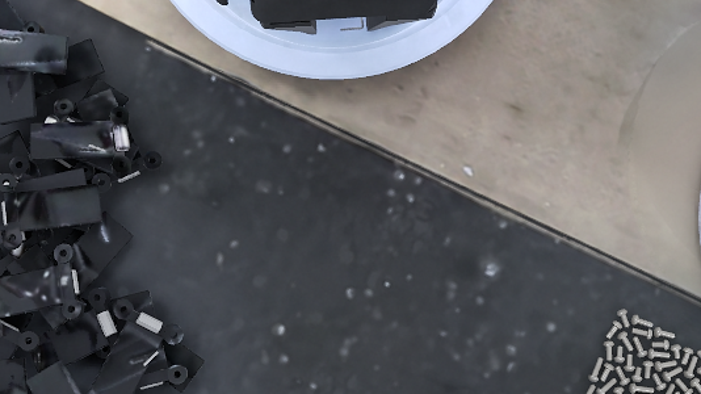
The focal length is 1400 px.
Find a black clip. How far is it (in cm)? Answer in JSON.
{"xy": [68, 146], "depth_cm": 60.7}
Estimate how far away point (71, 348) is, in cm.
60.0
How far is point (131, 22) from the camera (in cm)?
63.5
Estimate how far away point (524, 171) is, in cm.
63.4
